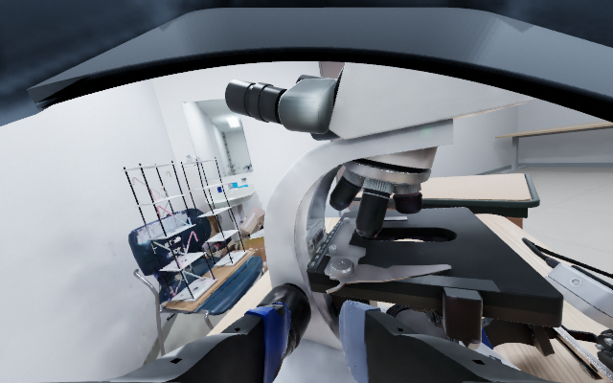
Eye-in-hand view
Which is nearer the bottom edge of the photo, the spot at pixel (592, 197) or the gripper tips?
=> the gripper tips
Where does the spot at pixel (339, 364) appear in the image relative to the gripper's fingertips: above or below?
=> below
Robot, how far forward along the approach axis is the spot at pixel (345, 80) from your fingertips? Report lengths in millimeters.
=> roughly 18 mm
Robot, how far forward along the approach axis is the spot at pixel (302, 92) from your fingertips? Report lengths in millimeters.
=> roughly 26 mm
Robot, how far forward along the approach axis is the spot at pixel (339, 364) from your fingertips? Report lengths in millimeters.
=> roughly 98 mm
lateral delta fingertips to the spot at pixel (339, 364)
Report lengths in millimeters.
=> right by 30 mm
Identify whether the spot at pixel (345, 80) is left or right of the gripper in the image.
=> right
